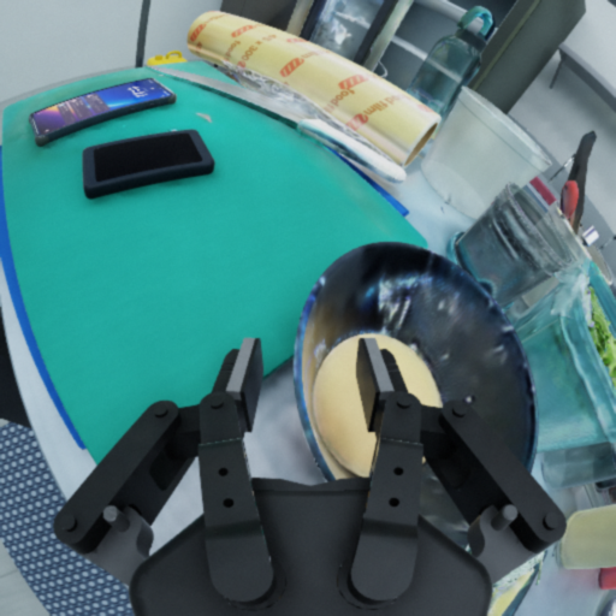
Required end-effector translation to the chef knife? Use a full sentence.
To touch the chef knife, the robot must shift its gripper 3 millimeters right, 131 millimeters up and 262 millimeters forward.

State the gripper-frame displacement from the fingertips to the surface at [240, 110]. Use a full sentence.
I can touch the surface at [240, 110] with my fingertips by moving 82 millimeters left, 152 millimeters up and 274 millimeters forward.

Estimate how much forward motion is left before the fingertips come level with the translucent plastic tub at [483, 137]. Use a full sentence.
The approach depth from the fingertips to the translucent plastic tub is about 266 millimeters.

vertical offset, wrist-cam image, gripper line to the translucent plastic tub
Use a full sentence.
In the tool frame, the up-or-down offset from the tool line to the translucent plastic tub is 137 millimeters up.

Looking at this frame, how far are the fingertips from the smartphone at [84, 108]? Use a full sentence.
From the end effector fingertips to the smartphone at [84, 108] it is 344 millimeters.

In the direction the gripper is pointing, how far off is the surface at [491, 373]? Use a full sentence.
Measured along the approach axis, the fingertips are short of the surface at [491, 373] by 38 millimeters.

Quick one: is the translucent plastic tub leftward of the tool tip?
No.

